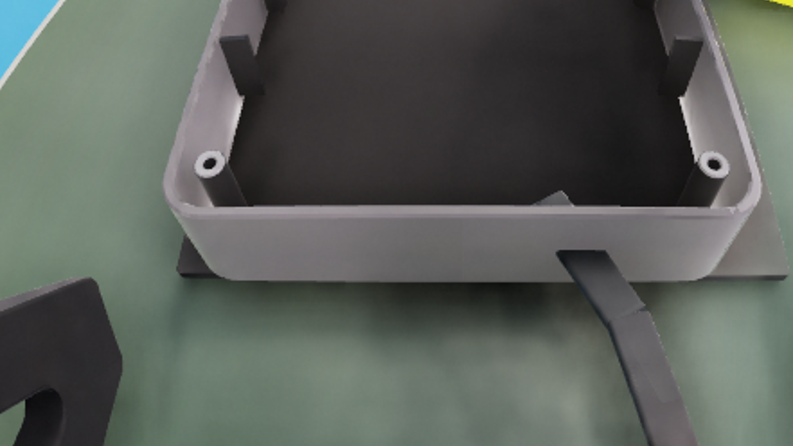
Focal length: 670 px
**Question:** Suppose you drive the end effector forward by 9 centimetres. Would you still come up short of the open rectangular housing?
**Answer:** no

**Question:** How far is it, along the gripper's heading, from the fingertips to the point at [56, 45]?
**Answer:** approximately 7.5 centimetres

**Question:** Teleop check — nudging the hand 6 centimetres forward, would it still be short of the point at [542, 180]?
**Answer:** no

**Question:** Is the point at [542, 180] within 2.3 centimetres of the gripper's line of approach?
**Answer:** yes

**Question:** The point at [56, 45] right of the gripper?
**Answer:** no

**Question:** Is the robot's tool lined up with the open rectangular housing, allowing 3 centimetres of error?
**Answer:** yes

